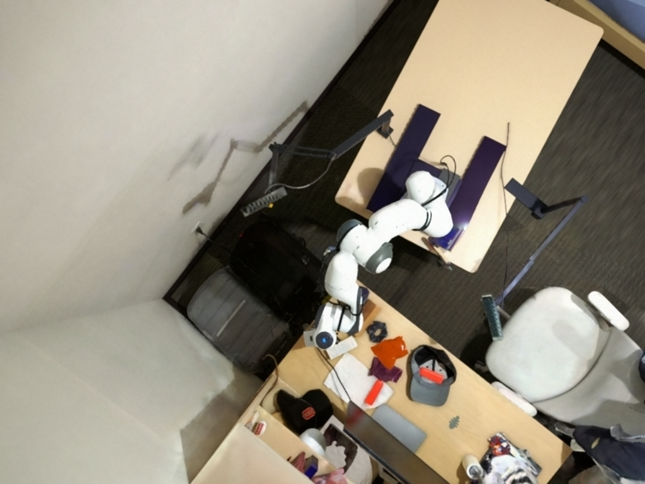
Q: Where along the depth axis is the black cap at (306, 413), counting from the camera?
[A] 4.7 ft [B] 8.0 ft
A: [B]
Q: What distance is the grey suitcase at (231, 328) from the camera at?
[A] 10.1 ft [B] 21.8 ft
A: [A]
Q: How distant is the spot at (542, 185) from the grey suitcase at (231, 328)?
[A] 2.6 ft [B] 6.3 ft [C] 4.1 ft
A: [B]
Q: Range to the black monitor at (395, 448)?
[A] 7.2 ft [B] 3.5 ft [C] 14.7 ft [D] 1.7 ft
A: [A]
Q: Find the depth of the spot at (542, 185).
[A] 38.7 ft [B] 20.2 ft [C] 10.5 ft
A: [C]
